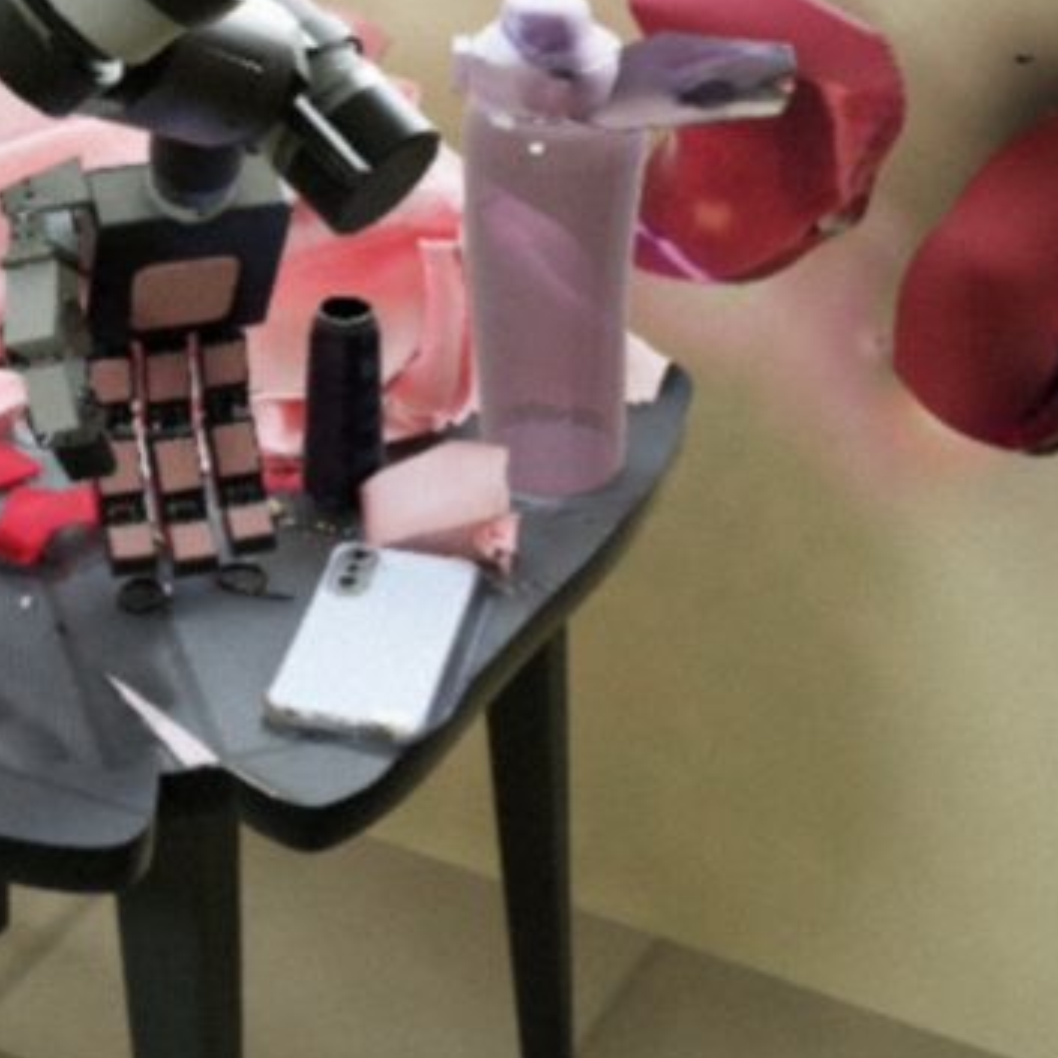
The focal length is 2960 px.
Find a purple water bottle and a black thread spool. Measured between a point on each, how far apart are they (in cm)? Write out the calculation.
Purple water bottle: at (555, 391), depth ≈ 177.0 cm
Black thread spool: at (349, 409), depth ≈ 175.1 cm
Gap across the image ≈ 12.4 cm
Depth gap = 177.0 - 175.1 = 1.9 cm
Distance = √(gap across the image² + depth gap²) = √(12.4² + 1.9²) = 12.5 cm
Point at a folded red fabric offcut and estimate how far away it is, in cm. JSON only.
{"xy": [46, 511], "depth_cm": 174.7}
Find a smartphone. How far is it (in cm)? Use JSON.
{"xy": [412, 621], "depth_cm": 166.9}
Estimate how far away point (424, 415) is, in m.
1.842
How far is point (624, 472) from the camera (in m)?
1.835
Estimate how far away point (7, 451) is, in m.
1.844
